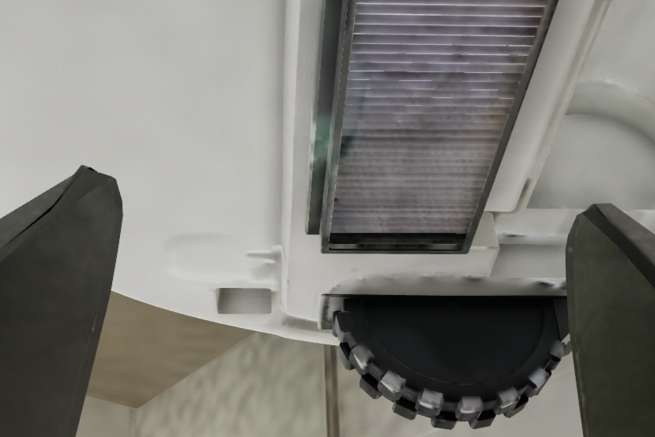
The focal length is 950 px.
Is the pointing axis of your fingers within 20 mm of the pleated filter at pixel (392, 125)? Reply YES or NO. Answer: NO.
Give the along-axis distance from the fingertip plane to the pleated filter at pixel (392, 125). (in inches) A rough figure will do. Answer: Still 2 in.
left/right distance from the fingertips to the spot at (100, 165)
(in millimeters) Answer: 65 mm left, roughly.
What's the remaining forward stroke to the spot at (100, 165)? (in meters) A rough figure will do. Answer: 0.06 m in the pointing direction.
